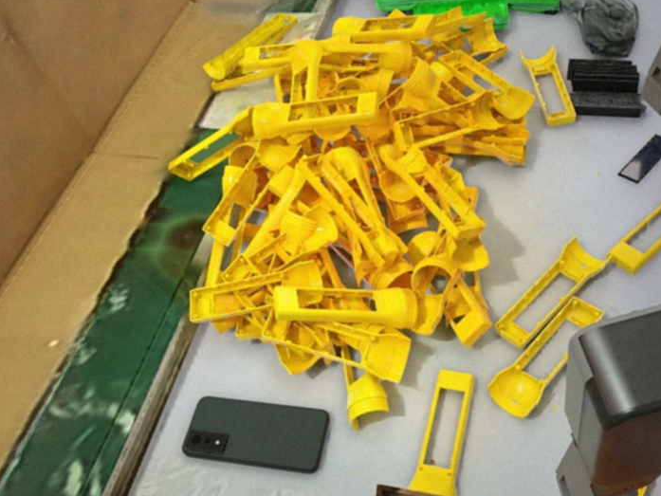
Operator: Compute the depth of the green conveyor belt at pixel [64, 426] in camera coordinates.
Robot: 83.8 centimeters.
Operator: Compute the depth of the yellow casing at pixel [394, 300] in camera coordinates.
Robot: 85.4 centimeters.
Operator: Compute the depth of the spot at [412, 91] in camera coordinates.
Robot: 97.4 centimeters.
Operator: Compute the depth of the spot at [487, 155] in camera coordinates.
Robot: 103.0 centimeters.
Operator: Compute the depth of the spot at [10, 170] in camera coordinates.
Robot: 99.4 centimeters.
